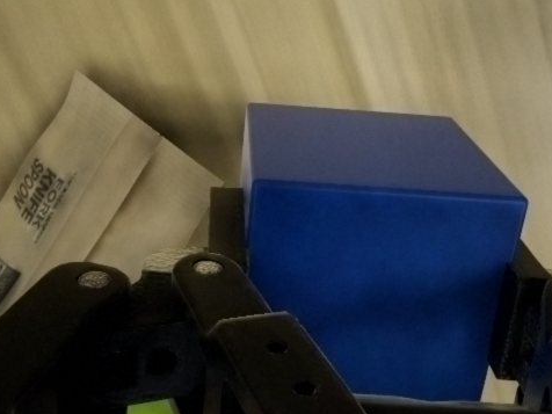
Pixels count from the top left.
What is the true 3D distance from the spot at (x=416, y=160) to the spot at (x=44, y=48)?
1) 0.127 m
2) 0.029 m
3) 0.047 m
4) 0.078 m
Answer: 1
What is the true 3D distance from the spot at (x=200, y=413) to the spot at (x=267, y=241)?
1) 0.062 m
2) 0.120 m
3) 0.231 m
4) 0.032 m
Answer: 4
What is the true 3D distance from the spot at (x=270, y=21) to the spot at (x=210, y=64)?
1) 0.022 m
2) 0.048 m
3) 0.033 m
Answer: 1
Is the gap between the camera and the spot at (x=416, y=160) smaller than 0.2 m?
1) Yes
2) No
Answer: 1
Distance of the spot at (x=22, y=287) from the lens?
1) 0.157 m
2) 0.228 m
Answer: 2
